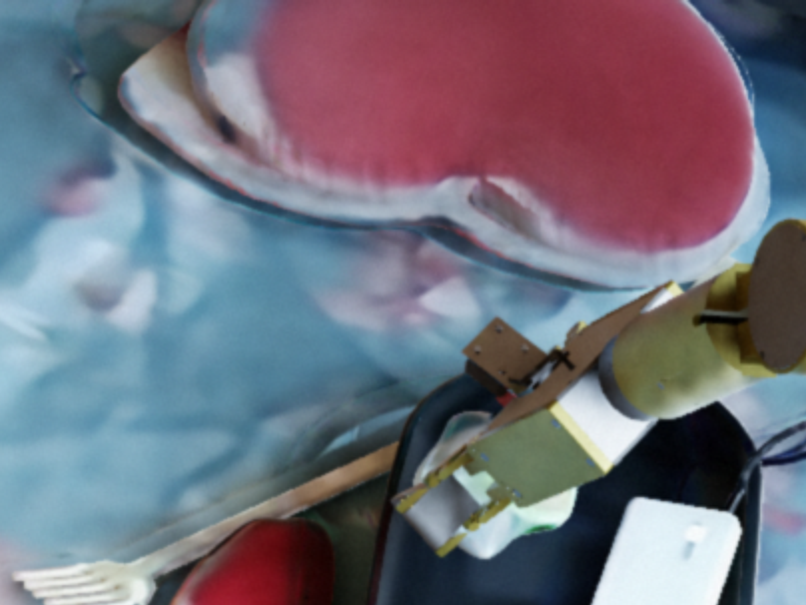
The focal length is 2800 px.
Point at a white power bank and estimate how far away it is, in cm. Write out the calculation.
Position in the image: (681, 560)
Opposite edges: (608, 559), (717, 597)
Span in pixels = sqrt((717 - 608)^2 + (597 - 559)^2) = 115 px
Actual span: about 6.2 cm
Depth = focal length * actual span / span in pixels = 2800 * 6.2 / 115 = 151.0 cm
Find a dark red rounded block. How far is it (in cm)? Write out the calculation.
Position in the image: (214, 602)
Opposite edges: (186, 578), (334, 578)
Span in pixels = 334 - 186 = 148 px
Actual span: about 8.0 cm
Depth = focal length * actual span / span in pixels = 2800 * 8.0 / 148 = 151.4 cm
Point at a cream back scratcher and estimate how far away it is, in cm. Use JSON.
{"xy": [76, 590], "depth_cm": 150.6}
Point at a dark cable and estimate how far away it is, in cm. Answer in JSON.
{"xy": [753, 462], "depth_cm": 146.8}
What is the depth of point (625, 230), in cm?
159.2
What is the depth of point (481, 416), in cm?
144.2
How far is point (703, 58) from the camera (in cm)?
165.9
